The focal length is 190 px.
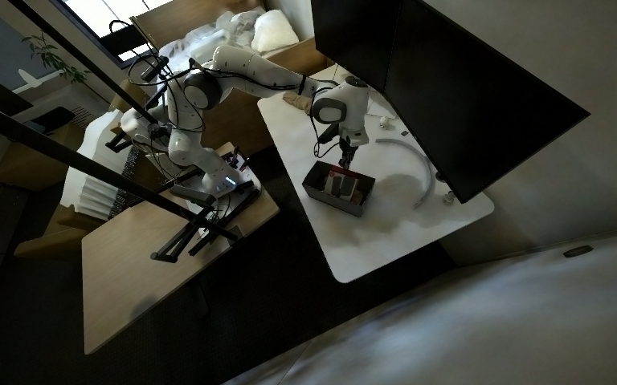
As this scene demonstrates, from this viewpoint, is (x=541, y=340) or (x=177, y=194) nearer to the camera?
(x=541, y=340)

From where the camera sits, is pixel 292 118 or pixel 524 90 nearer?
pixel 524 90

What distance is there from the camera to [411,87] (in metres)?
0.71

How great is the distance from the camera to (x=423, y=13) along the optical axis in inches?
22.07

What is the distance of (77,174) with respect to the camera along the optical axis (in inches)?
54.78

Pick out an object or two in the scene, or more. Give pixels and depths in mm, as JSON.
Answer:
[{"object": "grey box", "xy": [308, 184], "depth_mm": 927}, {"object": "monitor", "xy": [492, 111], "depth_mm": 451}]

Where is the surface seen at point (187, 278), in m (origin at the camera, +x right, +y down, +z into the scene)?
(-0.596, 0.426, 0.943)

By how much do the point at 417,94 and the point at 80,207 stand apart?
211.2 cm

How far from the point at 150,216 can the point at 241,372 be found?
1.24 meters

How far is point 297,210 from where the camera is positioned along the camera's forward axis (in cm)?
183.1

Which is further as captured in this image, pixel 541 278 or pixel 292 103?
pixel 292 103

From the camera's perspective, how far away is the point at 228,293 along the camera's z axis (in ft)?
5.29

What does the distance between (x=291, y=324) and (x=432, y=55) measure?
1710mm

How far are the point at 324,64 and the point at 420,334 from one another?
1.69m

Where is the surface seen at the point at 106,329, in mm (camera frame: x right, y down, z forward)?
(-957, 649, 905)

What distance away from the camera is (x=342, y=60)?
1.05 metres

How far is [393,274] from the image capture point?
4.721 ft

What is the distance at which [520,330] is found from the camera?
0.32 meters
